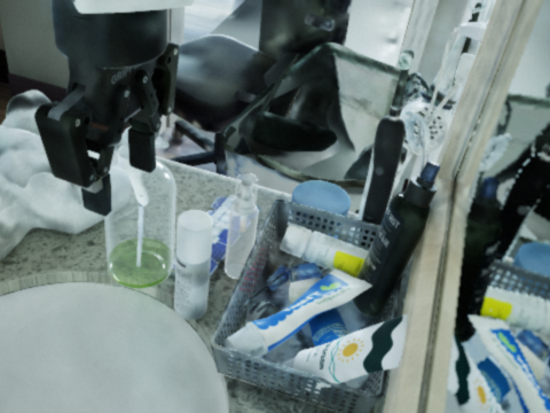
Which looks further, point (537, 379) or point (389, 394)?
point (389, 394)

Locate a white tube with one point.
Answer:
(346, 363)

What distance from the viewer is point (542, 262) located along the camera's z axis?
0.794 ft

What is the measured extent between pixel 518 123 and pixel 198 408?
454 millimetres

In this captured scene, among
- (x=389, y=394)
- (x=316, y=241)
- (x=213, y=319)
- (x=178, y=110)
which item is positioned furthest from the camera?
(x=178, y=110)

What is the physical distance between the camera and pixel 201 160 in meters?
2.217

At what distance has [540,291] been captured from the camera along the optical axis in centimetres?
23.3

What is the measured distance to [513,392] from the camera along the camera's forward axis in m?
0.228

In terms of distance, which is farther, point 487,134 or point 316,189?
point 316,189

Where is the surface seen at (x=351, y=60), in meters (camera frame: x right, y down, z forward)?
(0.189, -0.363, 1.538)

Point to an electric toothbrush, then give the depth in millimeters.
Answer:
[391, 139], 640 millimeters

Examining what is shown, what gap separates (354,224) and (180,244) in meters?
0.216

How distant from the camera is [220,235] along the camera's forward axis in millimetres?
712

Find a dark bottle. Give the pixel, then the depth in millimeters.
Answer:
(382, 257), 619 millimeters

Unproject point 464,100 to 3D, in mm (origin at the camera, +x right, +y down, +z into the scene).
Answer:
(179, -100, 590)

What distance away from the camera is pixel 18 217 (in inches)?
27.03

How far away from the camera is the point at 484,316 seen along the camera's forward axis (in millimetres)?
315

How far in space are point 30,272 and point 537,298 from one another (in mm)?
557

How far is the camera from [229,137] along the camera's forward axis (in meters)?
1.440

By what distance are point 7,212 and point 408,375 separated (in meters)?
0.477
